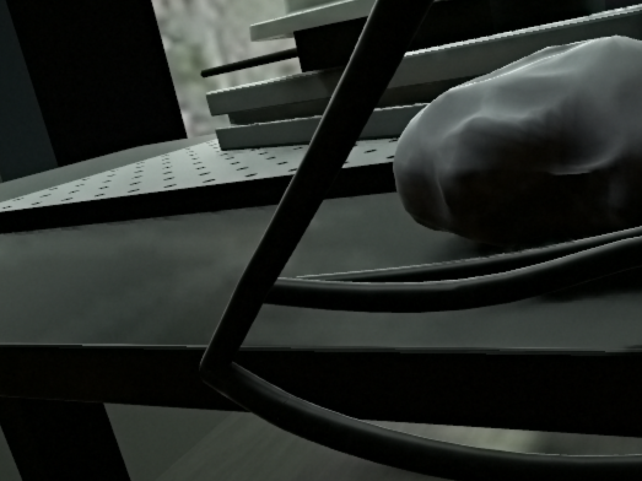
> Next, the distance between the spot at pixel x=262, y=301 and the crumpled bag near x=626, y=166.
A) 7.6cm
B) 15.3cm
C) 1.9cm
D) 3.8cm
A
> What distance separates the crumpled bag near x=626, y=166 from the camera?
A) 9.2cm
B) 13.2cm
B
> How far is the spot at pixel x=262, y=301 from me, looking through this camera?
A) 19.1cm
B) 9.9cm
B
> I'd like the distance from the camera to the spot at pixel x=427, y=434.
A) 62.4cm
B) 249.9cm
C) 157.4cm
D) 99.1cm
C
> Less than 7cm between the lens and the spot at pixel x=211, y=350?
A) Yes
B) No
B
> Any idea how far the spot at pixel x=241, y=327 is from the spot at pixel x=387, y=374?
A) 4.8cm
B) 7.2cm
A
